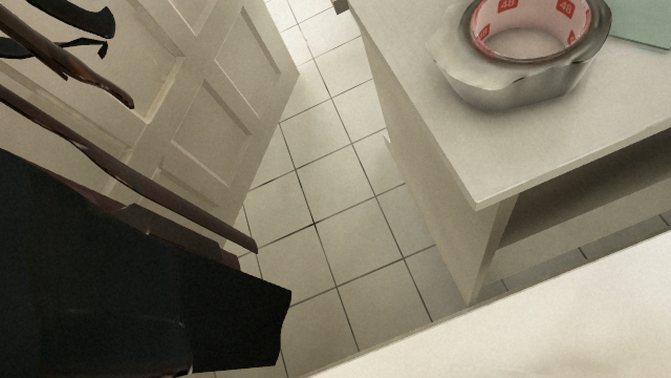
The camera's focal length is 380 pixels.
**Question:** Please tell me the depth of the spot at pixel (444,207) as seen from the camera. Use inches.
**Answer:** The depth is 24.8 in.

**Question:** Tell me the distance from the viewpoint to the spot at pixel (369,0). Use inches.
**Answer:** Somewhere near 15.4 in.

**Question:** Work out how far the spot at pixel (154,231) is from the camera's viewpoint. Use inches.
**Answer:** Approximately 16.8 in.

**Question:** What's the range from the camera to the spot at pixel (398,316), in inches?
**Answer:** Looks like 38.8 in.

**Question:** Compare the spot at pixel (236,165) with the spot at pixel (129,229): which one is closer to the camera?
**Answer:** The spot at pixel (129,229), by the look of it.

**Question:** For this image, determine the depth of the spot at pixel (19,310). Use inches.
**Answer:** 10.9 in.

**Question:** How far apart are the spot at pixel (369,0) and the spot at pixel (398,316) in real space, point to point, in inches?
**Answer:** Estimated: 31.7 in.

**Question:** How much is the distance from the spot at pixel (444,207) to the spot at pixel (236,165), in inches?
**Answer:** ~28.6 in

